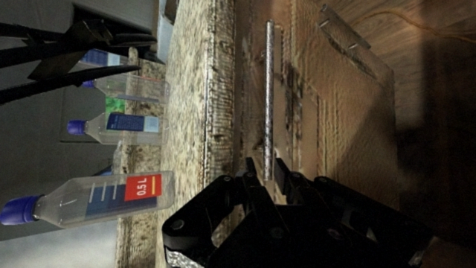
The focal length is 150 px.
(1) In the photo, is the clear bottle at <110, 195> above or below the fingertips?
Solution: In the photo, the clear bottle at <110, 195> is below the fingertips.
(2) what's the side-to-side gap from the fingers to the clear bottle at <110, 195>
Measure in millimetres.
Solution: Around 205 millimetres left.
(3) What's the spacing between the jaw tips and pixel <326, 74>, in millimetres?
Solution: About 271 millimetres.
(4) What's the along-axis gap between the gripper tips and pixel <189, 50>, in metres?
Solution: Around 0.076 metres to go.
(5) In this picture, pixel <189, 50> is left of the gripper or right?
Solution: Left, no doubt.
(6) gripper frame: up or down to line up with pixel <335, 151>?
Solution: In the gripper frame, pointing straight at pixel <335, 151> requires the gripper to move down.
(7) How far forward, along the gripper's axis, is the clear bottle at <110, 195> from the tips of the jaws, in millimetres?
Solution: Around 29 millimetres forward.
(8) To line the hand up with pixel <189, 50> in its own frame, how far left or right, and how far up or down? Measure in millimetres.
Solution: It's 95 millimetres left and 139 millimetres up in the gripper's frame.
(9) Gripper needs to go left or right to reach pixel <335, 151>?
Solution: Right for pixel <335, 151>.
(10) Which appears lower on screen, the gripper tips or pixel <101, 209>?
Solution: In the image, pixel <101, 209> appears lower than the gripper tips.
